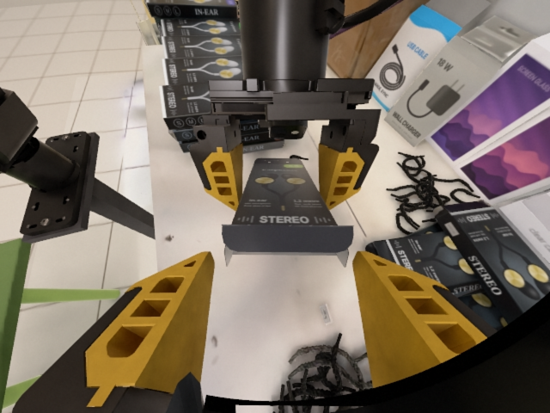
I want to know how far the black earphone box at pixel x=287, y=195 is from the grey charger box at pixel x=448, y=70. Roughly is fine.
=> 38 cm.
Estimate depth: the flat black box at pixel x=473, y=234. Roughly is fine.
=> 26 cm.
Camera-wise, the grey charger box at pixel x=448, y=70 or the black earphone box at pixel x=287, y=195, which is closer?
=> The black earphone box.
Which is closer to where the photo was taken from, the spot at x=59, y=292 or the spot at x=528, y=289?
=> The spot at x=528, y=289.
